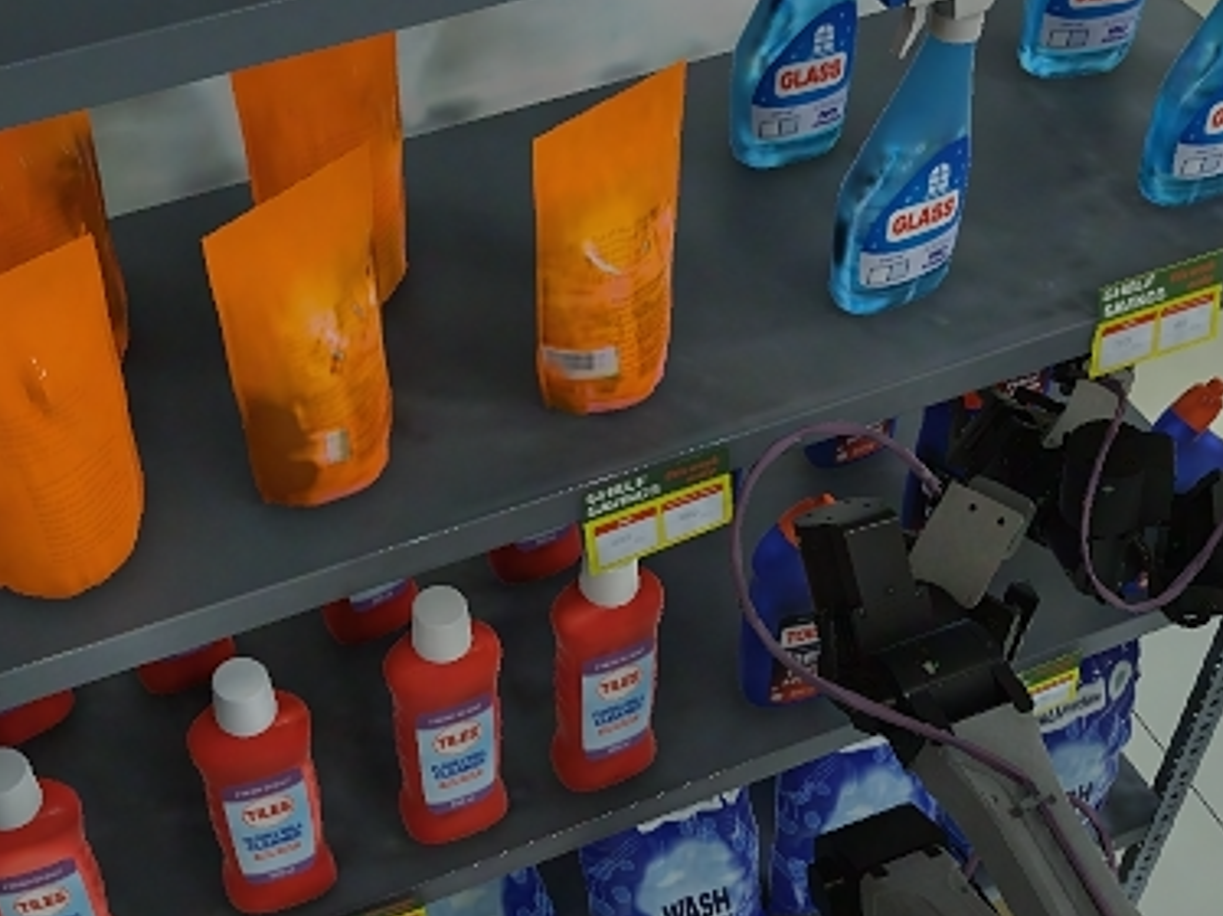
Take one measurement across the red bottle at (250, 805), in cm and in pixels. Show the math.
Actual size ≈ 7.8 cm
Edge pixels: (209, 814), (320, 792)
Size in the image = √((320 - 209)² + (814 - 792)²) = 113 px
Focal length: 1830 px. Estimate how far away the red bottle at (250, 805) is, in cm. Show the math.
Distance from the camera = focal length × actual size / size in the image = 1830 × 7.8 / 113 = 126.3 cm
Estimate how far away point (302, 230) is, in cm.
101.2
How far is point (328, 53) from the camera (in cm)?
112.9
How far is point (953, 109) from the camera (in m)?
1.121
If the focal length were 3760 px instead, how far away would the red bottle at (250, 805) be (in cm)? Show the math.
Distance from the camera = focal length × actual size / size in the image = 3760 × 7.8 / 113 = 259.5 cm
